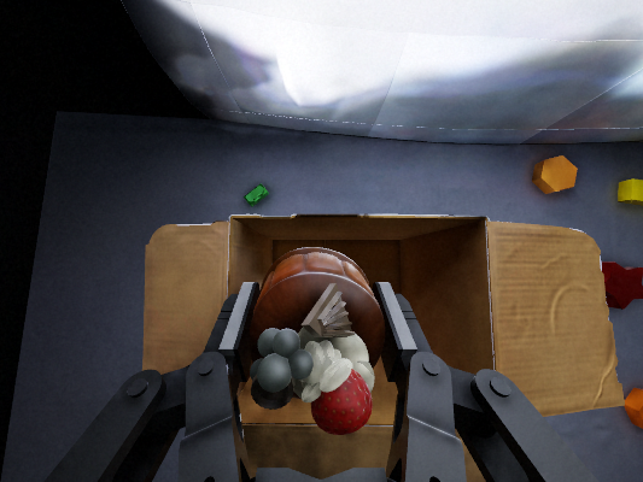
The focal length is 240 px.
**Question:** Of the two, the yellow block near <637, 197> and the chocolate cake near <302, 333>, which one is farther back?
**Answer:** The yellow block

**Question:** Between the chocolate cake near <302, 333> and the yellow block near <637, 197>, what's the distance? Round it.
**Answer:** 51 centimetres

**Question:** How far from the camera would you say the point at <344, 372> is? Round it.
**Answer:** 7 centimetres

